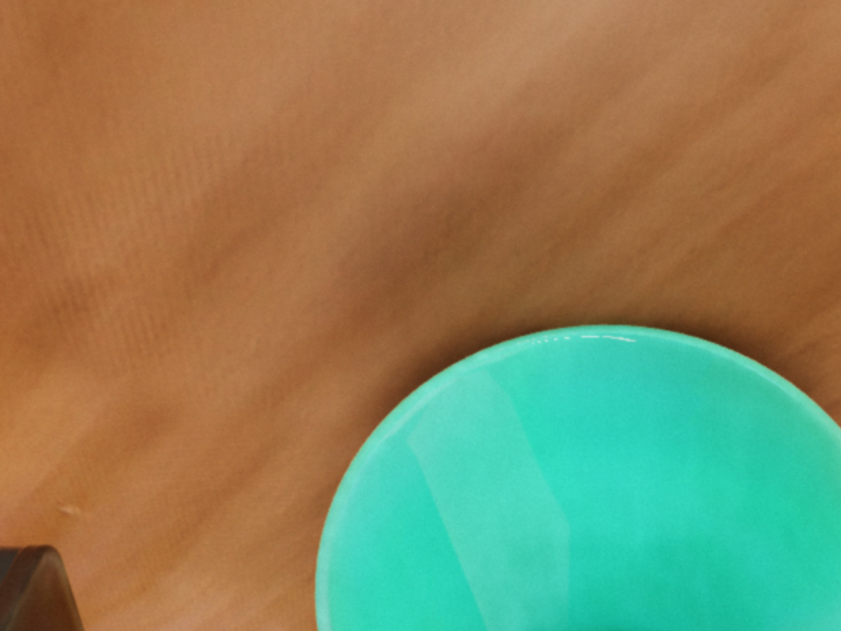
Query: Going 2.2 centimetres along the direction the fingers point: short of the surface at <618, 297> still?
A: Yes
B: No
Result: B
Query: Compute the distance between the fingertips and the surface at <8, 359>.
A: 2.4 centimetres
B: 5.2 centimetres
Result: B
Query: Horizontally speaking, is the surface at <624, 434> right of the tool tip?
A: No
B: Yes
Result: B
